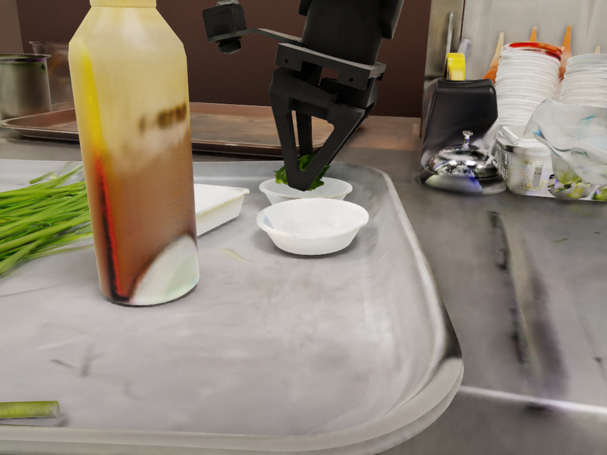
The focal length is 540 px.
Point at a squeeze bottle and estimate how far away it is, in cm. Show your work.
Pixel: (143, 218)
Edges: (81, 154), (191, 148)
Size in pixels = sqrt((191 - 81)^2 + (154 - 148)^2) = 110 px
True size: about 5.0 cm
Depth = focal length * true size / size in pixels = 540 * 5.0 / 110 = 24.5 cm
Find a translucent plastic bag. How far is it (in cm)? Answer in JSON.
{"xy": [577, 143], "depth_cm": 39.2}
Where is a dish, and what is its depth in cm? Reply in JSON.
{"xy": [305, 218], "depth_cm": 38.7}
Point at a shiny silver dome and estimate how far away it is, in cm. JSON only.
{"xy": [471, 166], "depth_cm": 49.4}
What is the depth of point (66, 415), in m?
0.19
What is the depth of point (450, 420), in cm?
22.1
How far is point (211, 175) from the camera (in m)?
0.49
